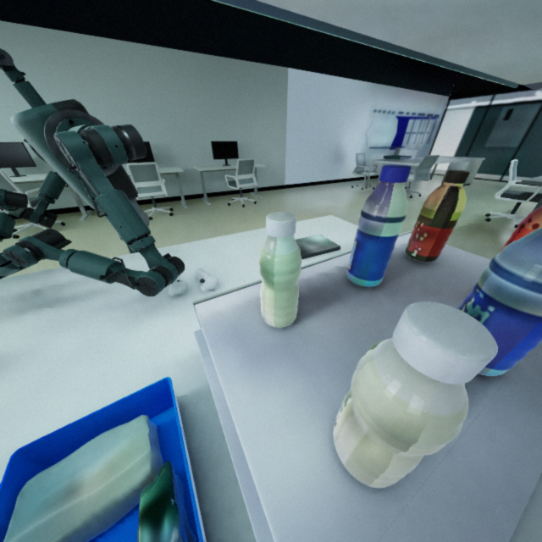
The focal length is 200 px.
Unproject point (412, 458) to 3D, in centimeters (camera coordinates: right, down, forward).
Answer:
(9.8, 12.9, 13.7)

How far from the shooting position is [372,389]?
126 millimetres

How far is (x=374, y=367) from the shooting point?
0.13 m

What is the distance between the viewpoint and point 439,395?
104mm

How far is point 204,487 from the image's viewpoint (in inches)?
11.41

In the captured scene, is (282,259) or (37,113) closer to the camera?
(282,259)

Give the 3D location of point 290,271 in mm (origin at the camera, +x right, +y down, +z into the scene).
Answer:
(25, 1, 263)

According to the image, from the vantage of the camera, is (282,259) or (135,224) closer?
(282,259)

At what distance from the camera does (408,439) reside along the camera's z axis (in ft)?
0.37

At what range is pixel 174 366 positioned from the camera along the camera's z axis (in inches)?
17.62

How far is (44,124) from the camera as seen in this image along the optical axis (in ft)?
1.75

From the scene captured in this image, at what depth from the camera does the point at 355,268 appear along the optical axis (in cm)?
40.3

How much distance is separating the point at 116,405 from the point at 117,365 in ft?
0.57

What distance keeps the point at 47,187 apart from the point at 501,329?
1.53 m

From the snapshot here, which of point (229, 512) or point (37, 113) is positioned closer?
point (229, 512)

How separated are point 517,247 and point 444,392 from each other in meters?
0.21

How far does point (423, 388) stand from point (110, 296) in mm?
816
